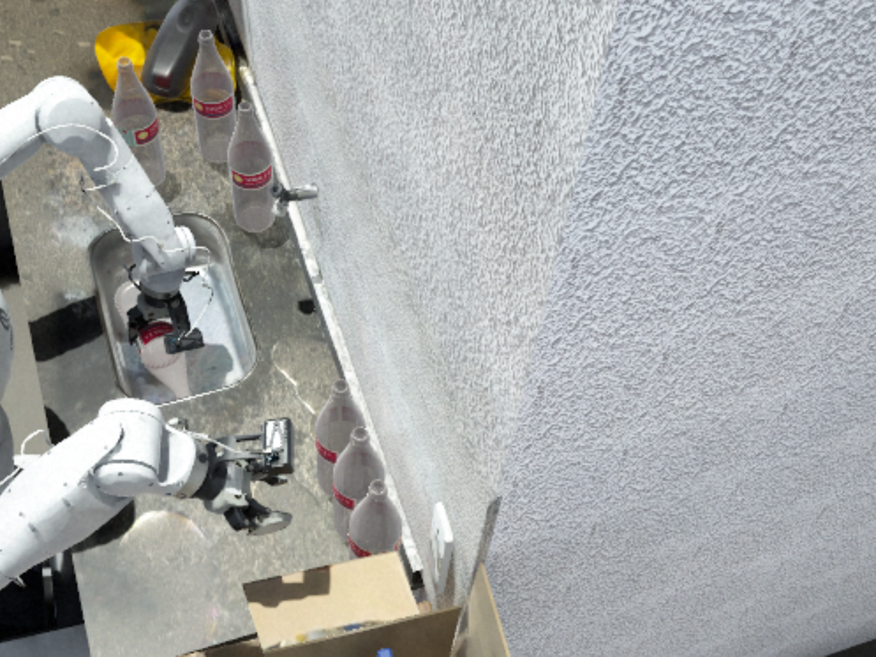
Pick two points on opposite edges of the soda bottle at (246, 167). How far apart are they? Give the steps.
True size ≈ 8.1 cm
Edges: (229, 168), (272, 166)
Apparent size = √((272 − 229)² + (168 − 166)²) = 43 px
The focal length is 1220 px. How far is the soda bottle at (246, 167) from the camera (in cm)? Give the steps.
Depth = focal length × true size / apparent size = 1220 × 8.1 / 43 = 229.8 cm
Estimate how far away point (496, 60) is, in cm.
109.1
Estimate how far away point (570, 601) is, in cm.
189.3
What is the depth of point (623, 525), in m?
1.686
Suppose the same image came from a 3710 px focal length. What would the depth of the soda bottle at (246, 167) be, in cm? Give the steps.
Depth = focal length × true size / apparent size = 3710 × 8.1 / 43 = 698.9 cm
